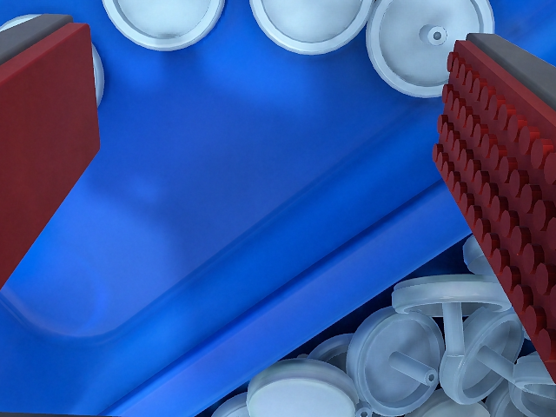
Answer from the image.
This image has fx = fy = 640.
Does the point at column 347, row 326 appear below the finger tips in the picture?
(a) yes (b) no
a
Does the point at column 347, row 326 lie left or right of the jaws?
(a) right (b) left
a
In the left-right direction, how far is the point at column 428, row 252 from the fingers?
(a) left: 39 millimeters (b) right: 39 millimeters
b
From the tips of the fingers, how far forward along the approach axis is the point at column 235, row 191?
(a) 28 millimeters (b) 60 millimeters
b
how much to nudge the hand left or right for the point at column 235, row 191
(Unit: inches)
Left: 0.4 inches
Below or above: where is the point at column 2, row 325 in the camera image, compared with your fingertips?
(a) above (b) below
b
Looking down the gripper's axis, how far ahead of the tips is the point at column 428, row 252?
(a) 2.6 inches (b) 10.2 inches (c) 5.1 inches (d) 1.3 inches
d
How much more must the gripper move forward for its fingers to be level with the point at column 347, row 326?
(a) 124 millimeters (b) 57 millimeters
b
